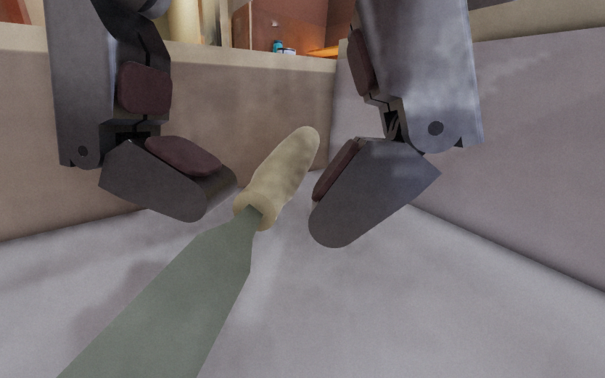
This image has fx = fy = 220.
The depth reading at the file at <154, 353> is 0.041 metres.
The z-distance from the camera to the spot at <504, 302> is 0.119 metres.
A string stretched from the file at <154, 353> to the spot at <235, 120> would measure 0.186 metres.
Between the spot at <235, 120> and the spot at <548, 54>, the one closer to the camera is the spot at <548, 54>.
